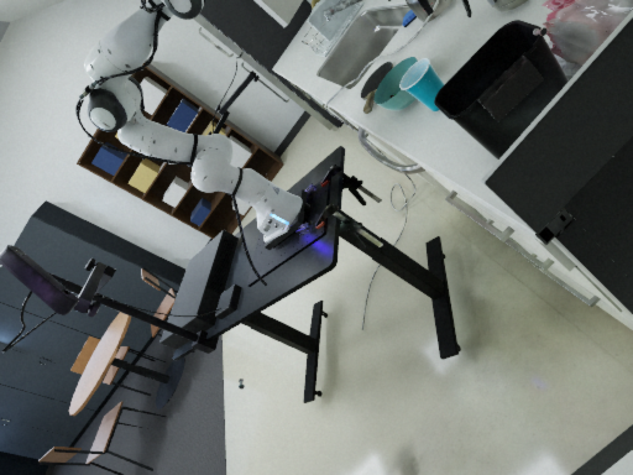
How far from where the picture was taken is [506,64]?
75.3cm

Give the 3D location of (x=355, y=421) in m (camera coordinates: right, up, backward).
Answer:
(0.188, -0.887, -1.906)

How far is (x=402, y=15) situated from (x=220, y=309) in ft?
5.059

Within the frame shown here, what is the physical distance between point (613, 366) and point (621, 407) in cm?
11.9

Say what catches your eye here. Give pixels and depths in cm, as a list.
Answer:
- blue plastic cup (427, 81): 98.7 cm

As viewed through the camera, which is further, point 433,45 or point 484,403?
point 484,403

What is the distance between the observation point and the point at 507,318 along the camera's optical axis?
1559 mm

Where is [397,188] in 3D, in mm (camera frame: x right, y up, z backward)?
(537, 324, -2616)

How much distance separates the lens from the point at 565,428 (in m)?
1.229

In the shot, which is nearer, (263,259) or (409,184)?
(263,259)

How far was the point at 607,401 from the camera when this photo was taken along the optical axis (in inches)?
46.49

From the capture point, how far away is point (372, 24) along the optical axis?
86.10 inches

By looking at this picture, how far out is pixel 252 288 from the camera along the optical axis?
1.538 m

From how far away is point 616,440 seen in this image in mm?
1040

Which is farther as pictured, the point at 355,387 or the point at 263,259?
the point at 355,387

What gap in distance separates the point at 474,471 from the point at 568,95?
1325mm

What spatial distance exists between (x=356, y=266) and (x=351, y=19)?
144.4 centimetres

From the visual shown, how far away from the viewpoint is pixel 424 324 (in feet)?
6.130
